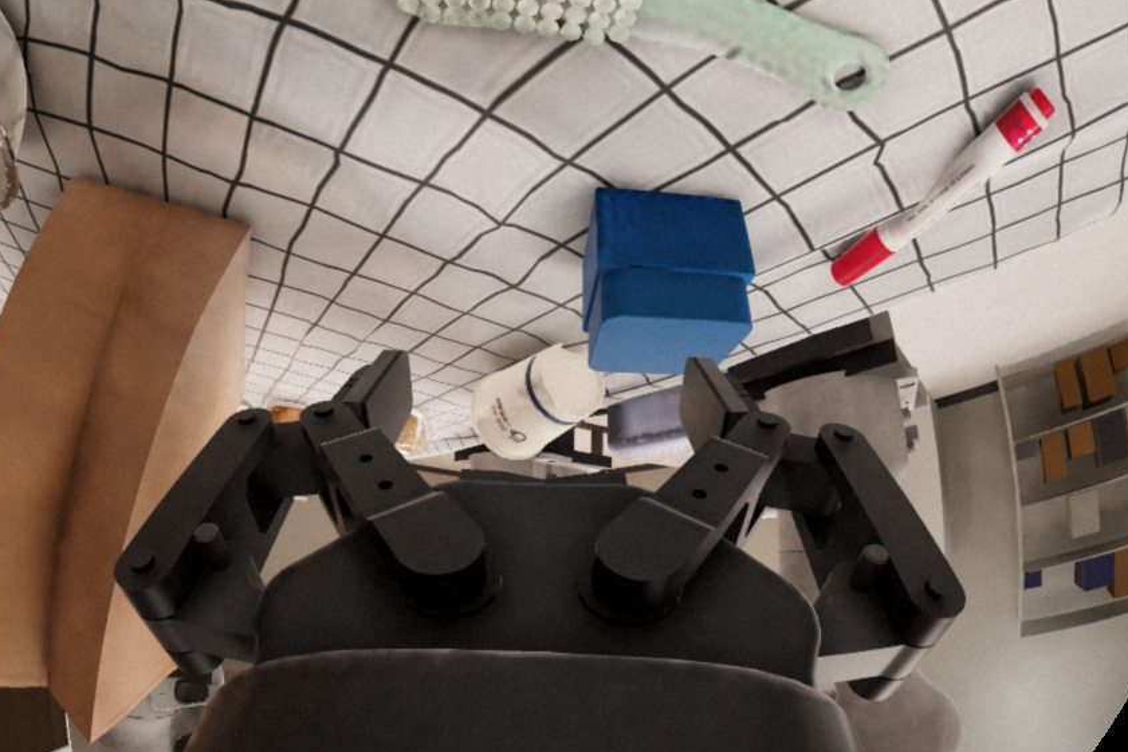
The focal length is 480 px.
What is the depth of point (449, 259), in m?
0.245
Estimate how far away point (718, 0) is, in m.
0.104
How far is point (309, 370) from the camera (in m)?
0.440
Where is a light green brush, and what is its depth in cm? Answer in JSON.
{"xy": [655, 2], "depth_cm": 10.8}
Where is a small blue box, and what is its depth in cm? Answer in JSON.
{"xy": [653, 310], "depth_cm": 16.7}
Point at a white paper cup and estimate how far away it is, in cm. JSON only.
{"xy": [521, 426], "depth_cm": 33.6}
